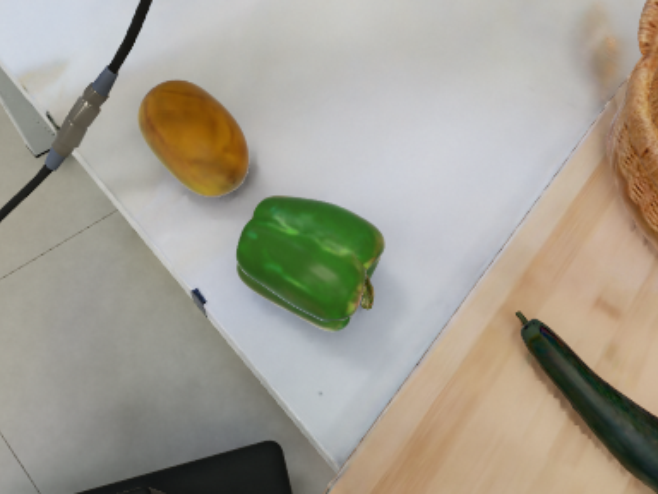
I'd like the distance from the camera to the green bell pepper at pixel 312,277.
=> Around 320 mm.
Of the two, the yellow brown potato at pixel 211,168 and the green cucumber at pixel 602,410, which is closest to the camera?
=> The green cucumber.
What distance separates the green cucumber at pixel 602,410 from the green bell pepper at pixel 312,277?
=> Around 184 mm.
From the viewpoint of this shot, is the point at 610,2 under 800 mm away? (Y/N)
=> Y.
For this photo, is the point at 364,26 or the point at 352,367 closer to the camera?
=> The point at 352,367.
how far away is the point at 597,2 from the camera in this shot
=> Around 564 mm.
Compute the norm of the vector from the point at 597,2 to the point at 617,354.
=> Around 390 mm.
